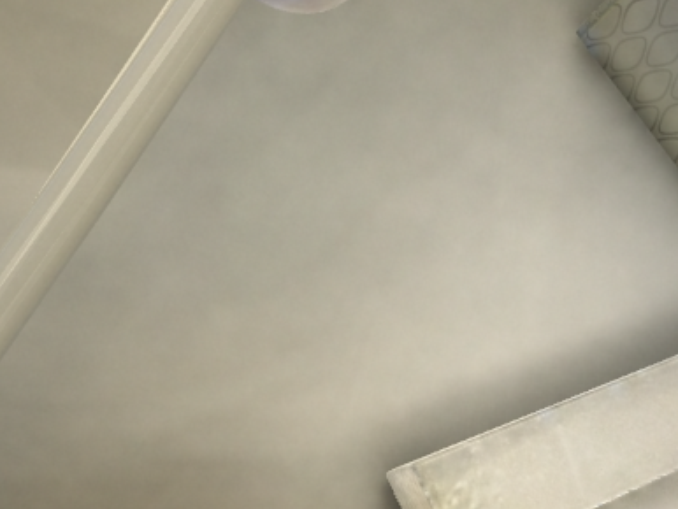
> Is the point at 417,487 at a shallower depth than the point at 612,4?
Yes.
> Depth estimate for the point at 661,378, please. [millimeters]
About 300 millimetres.
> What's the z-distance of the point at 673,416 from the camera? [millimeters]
The point at 673,416 sits about 298 millimetres away.
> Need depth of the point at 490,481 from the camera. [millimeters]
That's 281 millimetres.
